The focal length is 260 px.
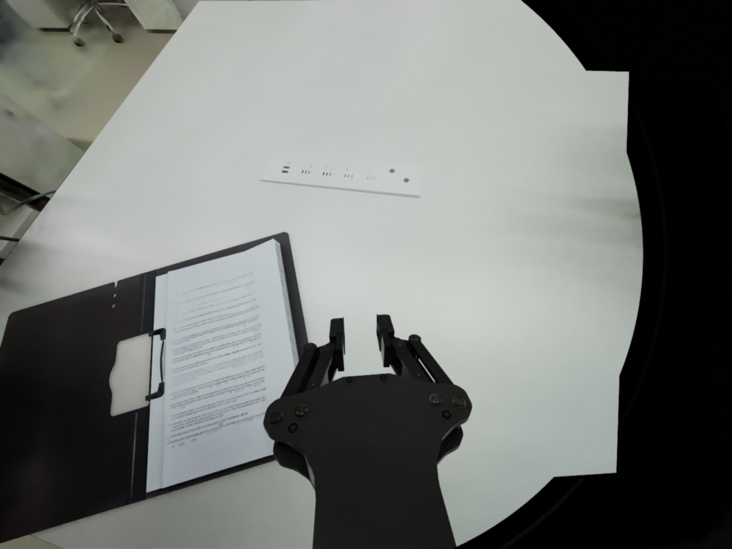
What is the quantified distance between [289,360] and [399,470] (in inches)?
11.16

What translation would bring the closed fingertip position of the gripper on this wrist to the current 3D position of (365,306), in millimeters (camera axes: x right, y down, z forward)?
(4, 15, 206)

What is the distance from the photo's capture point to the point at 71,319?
42.5 centimetres

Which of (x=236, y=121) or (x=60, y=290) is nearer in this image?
(x=60, y=290)

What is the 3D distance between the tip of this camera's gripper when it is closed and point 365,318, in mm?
202

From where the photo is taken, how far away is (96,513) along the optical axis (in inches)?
12.64

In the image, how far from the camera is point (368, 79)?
1.877 ft

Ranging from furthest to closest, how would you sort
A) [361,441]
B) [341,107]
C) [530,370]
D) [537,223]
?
[341,107], [537,223], [530,370], [361,441]

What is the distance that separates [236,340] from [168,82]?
70.8 centimetres

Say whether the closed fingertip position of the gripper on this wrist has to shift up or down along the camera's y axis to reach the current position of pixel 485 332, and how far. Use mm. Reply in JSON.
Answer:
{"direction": "down", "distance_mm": 46}

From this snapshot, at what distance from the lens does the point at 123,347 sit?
0.40 m

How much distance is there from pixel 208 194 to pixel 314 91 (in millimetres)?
329

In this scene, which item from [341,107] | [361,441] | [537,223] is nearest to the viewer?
[361,441]

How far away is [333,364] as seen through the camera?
0.497 ft

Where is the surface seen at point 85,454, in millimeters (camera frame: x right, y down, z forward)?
(-379, 244, 347)

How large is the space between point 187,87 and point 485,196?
74.4 centimetres

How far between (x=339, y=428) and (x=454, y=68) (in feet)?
2.33

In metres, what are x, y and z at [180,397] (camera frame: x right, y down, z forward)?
(-0.251, 0.167, 0.349)

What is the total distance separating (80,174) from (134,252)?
280 millimetres

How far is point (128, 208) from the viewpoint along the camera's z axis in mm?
505

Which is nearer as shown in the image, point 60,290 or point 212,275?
point 212,275

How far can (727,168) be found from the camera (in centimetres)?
1.2

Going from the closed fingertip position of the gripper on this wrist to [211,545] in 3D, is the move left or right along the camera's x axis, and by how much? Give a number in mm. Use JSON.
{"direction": "left", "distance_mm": 176}

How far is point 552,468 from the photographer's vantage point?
0.29 meters

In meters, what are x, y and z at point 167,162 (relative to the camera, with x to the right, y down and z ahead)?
(-0.417, -0.235, 0.541)

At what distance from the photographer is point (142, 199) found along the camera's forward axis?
0.51 meters

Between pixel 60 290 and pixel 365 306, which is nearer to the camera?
pixel 365 306
